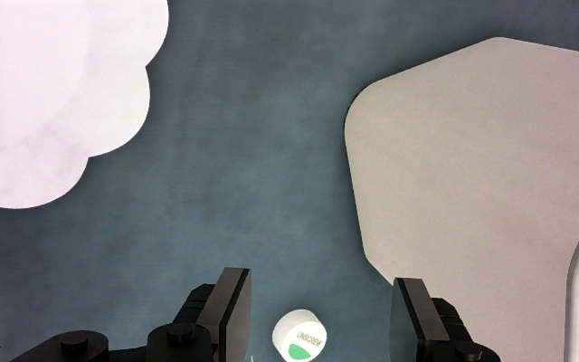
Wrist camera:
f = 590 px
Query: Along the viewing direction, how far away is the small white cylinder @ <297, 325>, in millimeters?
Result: 347 mm.
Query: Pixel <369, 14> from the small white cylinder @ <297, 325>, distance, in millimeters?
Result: 180 mm.
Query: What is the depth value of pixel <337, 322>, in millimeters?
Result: 379 mm.
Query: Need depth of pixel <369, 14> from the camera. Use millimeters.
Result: 306 mm.
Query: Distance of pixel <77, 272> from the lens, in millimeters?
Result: 290 mm.
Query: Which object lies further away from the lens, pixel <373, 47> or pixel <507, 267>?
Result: Pixel <373, 47>.
